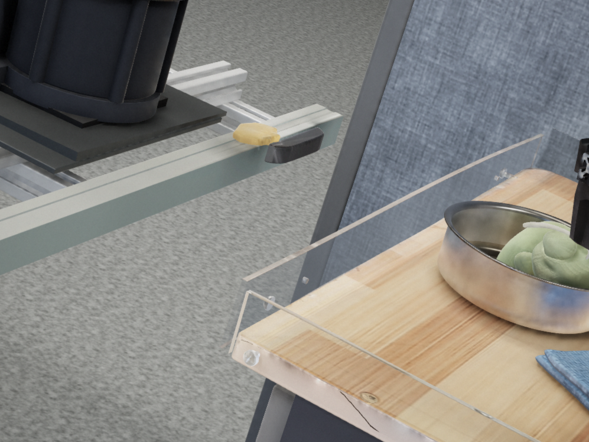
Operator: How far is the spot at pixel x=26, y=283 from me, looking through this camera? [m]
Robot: 1.96 meters
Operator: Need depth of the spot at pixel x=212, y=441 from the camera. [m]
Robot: 1.74 meters
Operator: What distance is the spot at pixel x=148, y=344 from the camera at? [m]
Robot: 1.91 meters
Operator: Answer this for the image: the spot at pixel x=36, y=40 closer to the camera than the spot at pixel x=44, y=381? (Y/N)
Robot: Y
